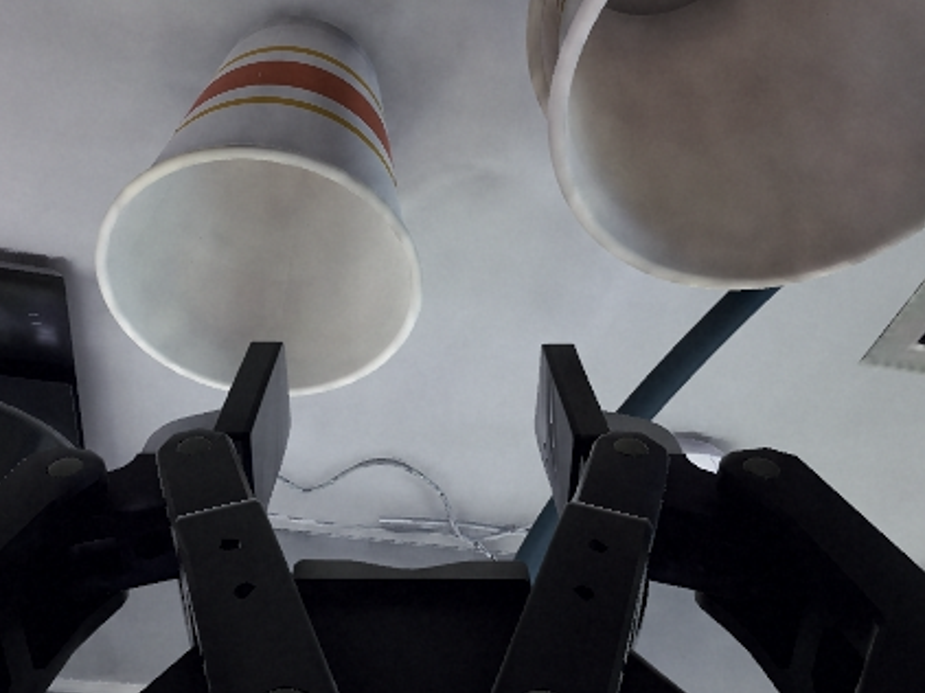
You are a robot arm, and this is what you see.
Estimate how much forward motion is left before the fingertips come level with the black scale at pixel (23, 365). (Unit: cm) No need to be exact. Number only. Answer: 19
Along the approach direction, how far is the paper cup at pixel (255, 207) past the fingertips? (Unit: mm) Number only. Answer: 136
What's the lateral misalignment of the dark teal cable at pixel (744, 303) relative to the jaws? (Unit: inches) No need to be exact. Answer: 3 right
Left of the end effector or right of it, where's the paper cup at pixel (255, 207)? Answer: left
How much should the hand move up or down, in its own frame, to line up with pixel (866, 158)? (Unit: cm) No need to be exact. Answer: 4 up
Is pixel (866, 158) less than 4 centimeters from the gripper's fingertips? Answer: nope
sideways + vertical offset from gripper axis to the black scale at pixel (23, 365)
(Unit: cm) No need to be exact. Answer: 18 left, then 9 down
